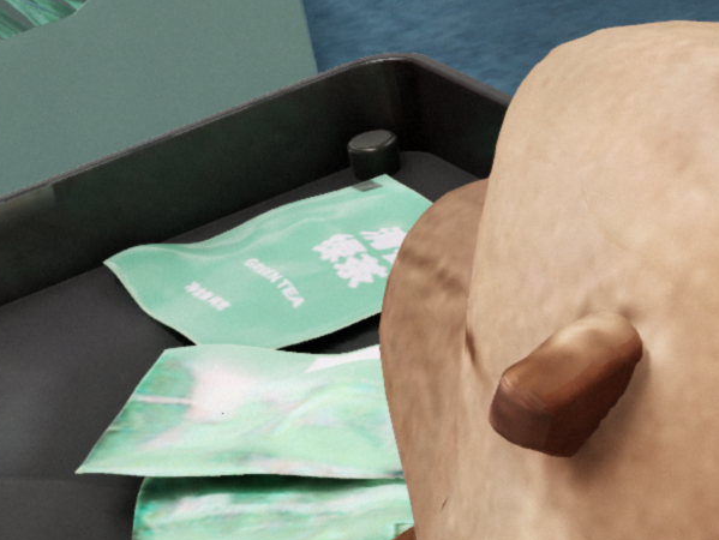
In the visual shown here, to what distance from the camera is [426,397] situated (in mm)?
572

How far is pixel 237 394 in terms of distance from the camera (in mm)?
800

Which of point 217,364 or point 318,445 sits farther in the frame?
point 217,364

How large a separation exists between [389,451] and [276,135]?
18.4cm

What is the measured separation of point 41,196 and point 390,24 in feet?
0.69

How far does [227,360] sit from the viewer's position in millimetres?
818

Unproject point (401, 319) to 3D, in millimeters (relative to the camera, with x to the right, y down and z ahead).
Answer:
(8, 9, 588)

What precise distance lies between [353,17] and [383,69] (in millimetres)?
155

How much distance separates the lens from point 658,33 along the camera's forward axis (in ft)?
1.80

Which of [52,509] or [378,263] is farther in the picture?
[378,263]

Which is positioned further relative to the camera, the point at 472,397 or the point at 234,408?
the point at 234,408

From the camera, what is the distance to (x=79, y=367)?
851 mm

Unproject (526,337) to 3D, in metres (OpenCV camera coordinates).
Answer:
(0.028, 0.011, 0.529)

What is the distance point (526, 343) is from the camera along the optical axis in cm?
52.8

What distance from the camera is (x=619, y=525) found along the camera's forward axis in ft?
1.66

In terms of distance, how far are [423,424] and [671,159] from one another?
0.08 metres

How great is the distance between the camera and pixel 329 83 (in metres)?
0.92
